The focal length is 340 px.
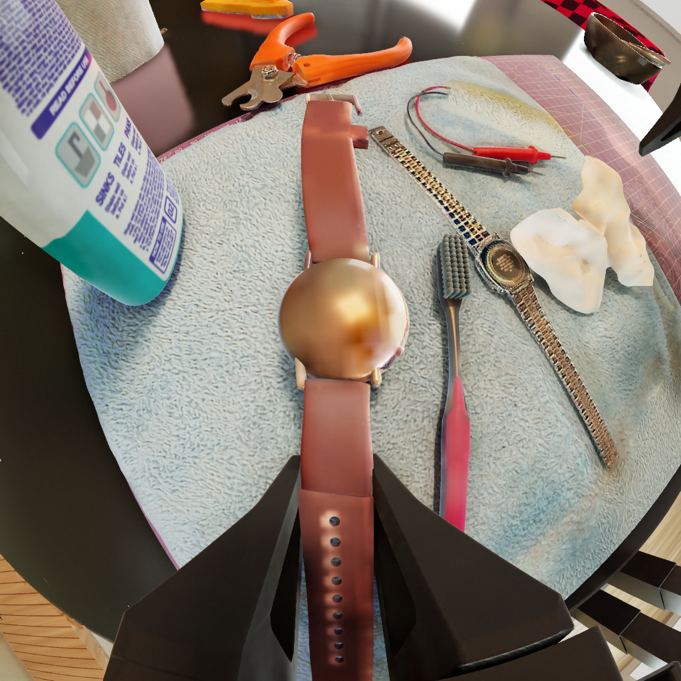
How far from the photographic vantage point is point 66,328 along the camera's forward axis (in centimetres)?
13.7

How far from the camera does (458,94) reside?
0.169 metres

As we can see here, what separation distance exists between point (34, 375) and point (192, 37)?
0.966 ft

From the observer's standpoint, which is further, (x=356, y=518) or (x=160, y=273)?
(x=160, y=273)

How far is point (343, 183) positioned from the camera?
0.364ft

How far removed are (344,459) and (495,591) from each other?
57 mm

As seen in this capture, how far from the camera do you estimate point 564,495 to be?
0.123 m

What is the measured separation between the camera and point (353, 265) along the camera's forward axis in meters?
0.103

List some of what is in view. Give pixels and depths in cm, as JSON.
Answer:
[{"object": "pink handled toothbrush", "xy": [458, 451], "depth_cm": 11.4}, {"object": "metal watch", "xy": [502, 265], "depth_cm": 13.6}, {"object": "black test probe", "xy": [476, 162], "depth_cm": 14.8}, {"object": "round brown container", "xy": [595, 52], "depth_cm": 21.1}, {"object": "burgundy strap round watch", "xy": [334, 319], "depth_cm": 9.8}, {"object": "orange-handled clippers", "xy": [274, 63], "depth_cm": 16.5}]

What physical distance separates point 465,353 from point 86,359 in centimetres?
16.7

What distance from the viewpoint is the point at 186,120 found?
167mm

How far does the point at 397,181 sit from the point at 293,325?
0.325ft

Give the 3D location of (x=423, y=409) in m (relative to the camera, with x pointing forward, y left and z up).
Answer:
(0.129, -0.033, -0.027)

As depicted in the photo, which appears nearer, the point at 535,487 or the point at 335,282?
the point at 335,282

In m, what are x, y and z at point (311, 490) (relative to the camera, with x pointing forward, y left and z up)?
(0.088, 0.008, -0.042)

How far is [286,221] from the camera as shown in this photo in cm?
14.4

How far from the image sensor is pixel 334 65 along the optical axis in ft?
0.526

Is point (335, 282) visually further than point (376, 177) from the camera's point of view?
No
